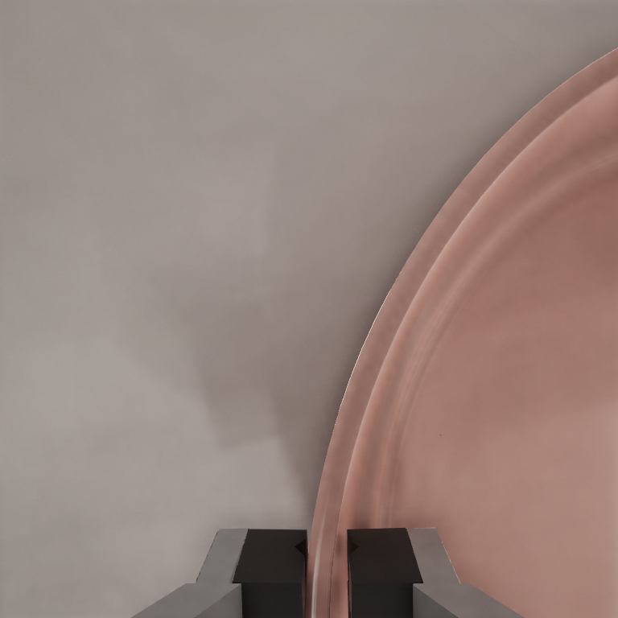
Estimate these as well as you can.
[request] What's the depth to the spot at (14, 298)?
[reply] I'd estimate 99 mm.
[request] What's the depth of the spot at (112, 347) in this frame?
[reply] That's 102 mm.
[request] Depth reading at the spot at (298, 362)?
[reply] 109 mm from the camera.
